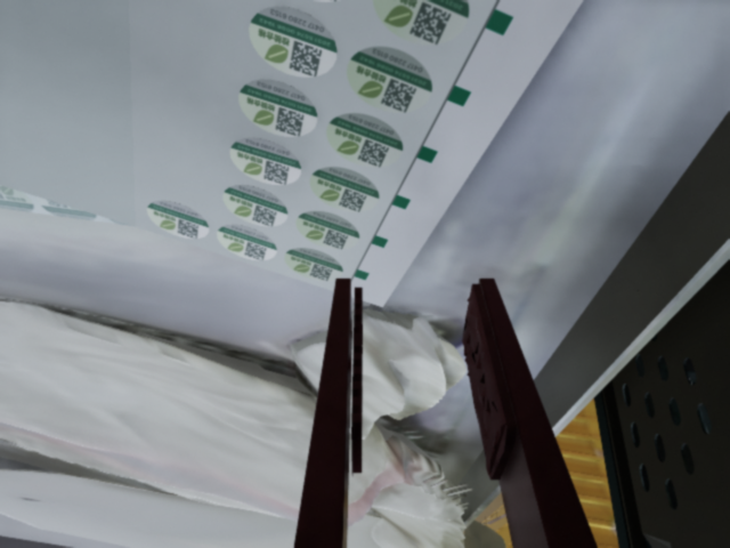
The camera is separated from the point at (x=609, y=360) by 18.8 cm.
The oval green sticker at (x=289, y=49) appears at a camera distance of 13.4 cm.
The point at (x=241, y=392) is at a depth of 27.3 cm.
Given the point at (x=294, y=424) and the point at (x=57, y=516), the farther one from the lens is the point at (x=57, y=516).
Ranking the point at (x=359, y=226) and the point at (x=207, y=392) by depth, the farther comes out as the point at (x=207, y=392).
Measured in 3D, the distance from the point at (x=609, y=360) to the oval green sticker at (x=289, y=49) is 15.2 cm.
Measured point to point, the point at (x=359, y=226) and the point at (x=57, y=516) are 50.0 cm apart.
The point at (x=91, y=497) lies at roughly 43.5 cm from the camera.
